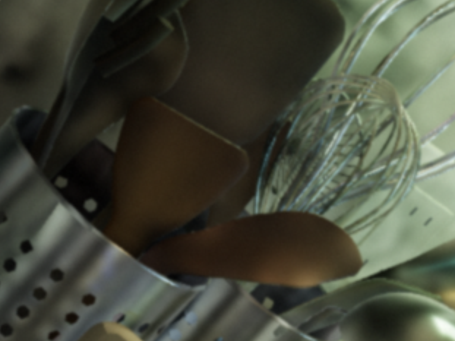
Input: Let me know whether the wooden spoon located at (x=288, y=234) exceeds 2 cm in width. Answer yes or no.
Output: Yes.
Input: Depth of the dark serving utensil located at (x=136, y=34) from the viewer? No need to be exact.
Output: Maybe 124 cm.
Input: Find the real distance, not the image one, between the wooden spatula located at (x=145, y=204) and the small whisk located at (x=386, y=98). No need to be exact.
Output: Somewhere around 13 cm.
